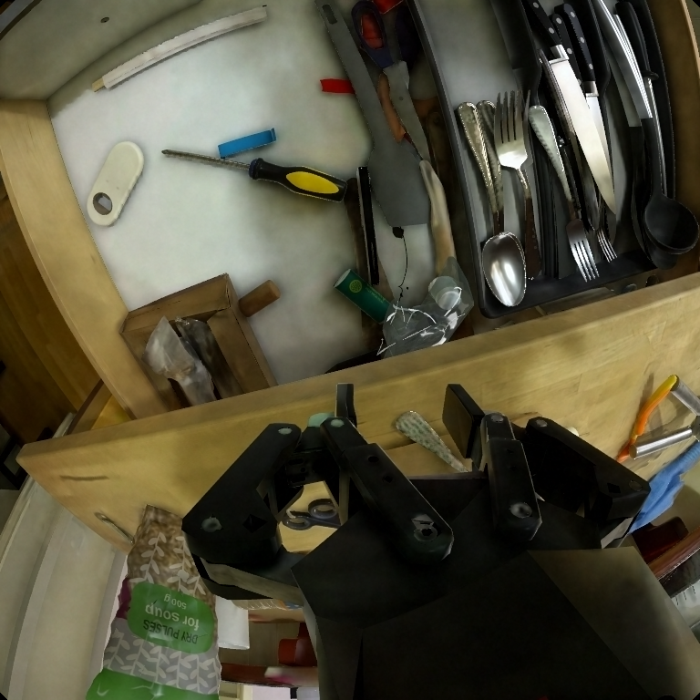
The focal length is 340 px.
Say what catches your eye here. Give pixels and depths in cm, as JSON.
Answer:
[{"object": "metal utensil", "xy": [413, 427], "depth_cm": 22.8}, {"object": "fork", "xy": [508, 154], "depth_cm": 28.4}, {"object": "grey spatula", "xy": [388, 165], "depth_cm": 30.0}, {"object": "black ladle", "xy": [672, 219], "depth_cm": 27.7}, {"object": "small translucent bag", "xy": [185, 370], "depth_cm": 36.0}]

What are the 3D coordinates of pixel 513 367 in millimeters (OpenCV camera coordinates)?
(111, 12, 210)

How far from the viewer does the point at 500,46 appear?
8.79 inches

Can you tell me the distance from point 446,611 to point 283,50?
1.269ft

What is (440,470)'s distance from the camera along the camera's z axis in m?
0.261

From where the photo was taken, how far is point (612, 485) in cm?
7.6

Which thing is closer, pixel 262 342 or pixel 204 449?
pixel 204 449

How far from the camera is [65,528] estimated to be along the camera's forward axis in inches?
39.70

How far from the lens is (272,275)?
361 mm

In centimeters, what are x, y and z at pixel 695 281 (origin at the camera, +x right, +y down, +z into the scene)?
(32.9, -6.5, 19.5)

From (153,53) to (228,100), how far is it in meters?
0.108

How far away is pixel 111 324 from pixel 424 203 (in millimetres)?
377

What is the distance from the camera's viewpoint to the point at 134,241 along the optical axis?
0.320 m

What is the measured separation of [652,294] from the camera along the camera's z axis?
0.659 feet

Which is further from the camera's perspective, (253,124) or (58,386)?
(58,386)

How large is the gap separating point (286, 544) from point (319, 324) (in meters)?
0.258

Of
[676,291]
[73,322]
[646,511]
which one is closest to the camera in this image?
[676,291]

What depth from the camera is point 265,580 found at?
63 mm
